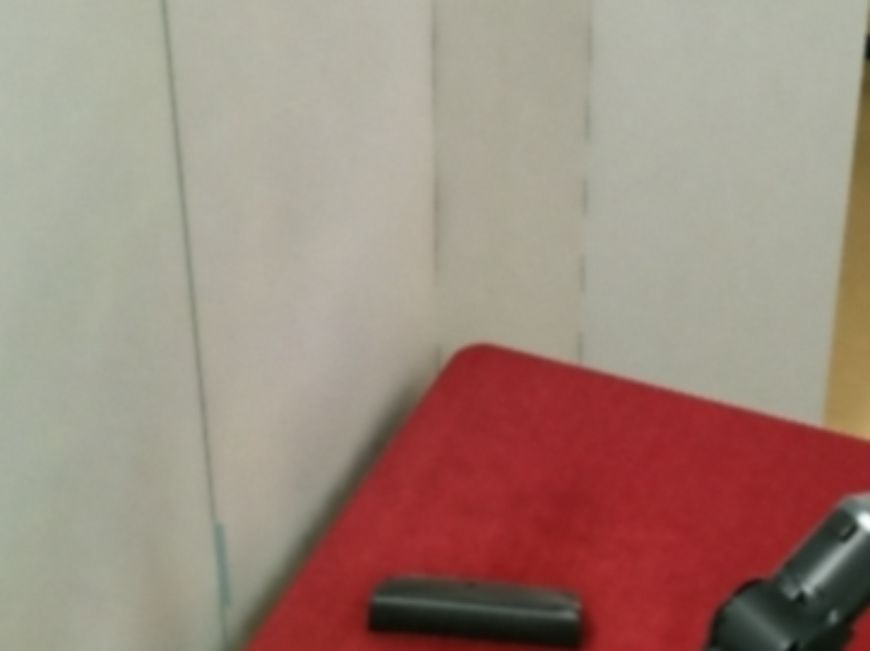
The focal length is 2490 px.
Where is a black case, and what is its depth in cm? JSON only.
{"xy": [534, 618], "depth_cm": 199.6}
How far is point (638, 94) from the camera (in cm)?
262.5
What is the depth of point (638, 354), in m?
2.858
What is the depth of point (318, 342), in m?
2.083
